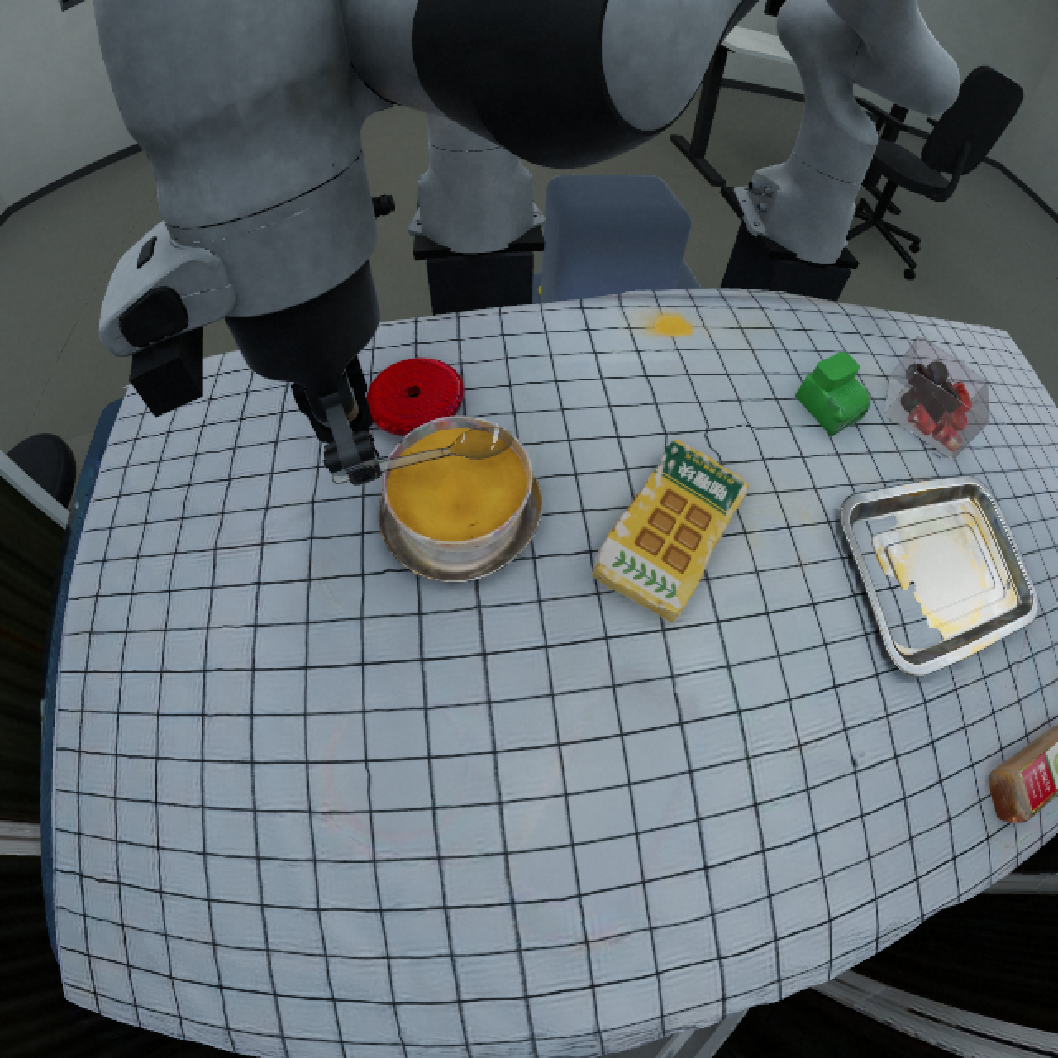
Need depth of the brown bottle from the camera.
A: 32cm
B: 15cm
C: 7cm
A

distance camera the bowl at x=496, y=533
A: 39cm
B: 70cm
A

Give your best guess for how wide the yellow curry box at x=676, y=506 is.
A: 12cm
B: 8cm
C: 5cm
B

